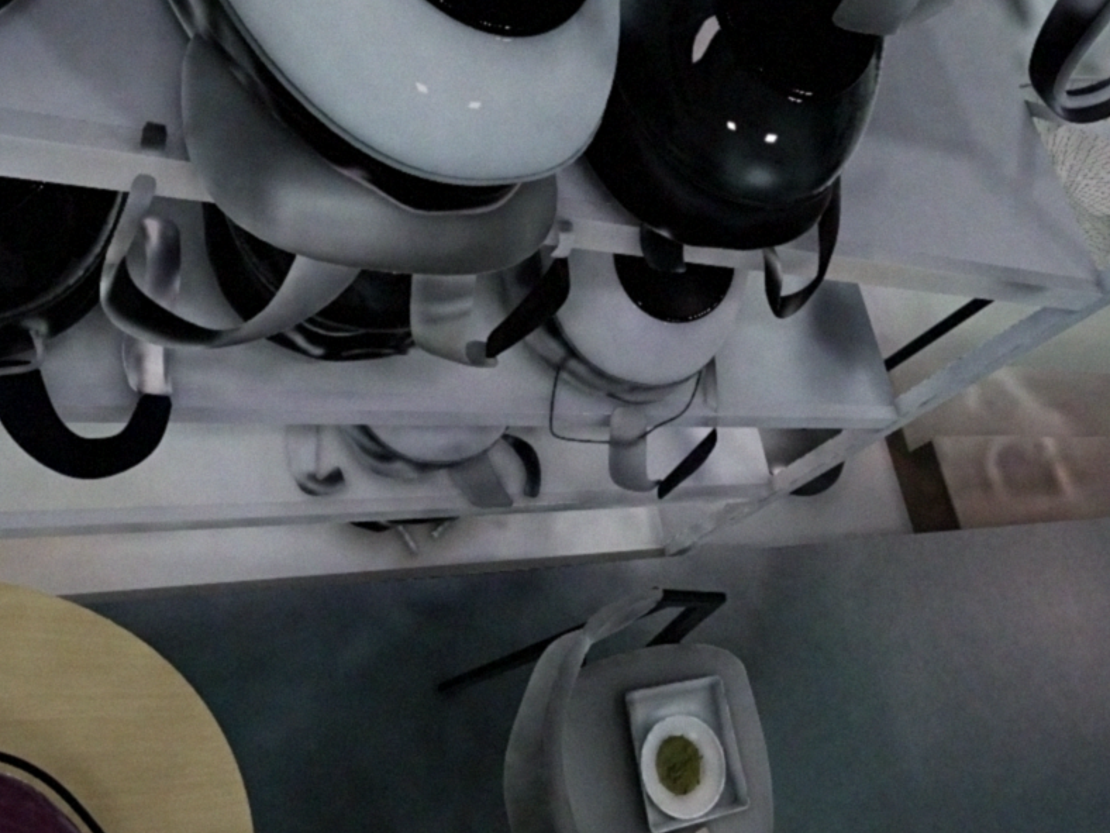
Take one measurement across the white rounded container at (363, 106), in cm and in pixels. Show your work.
True size ≈ 29.8 cm
Endpoints: (181, 96), (601, 121)
Apparent size = sqrt((601 - 181)^2 + (121 - 96)^2) = 421 px
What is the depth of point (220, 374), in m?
1.05
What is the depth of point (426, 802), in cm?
166.4
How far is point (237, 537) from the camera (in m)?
1.77
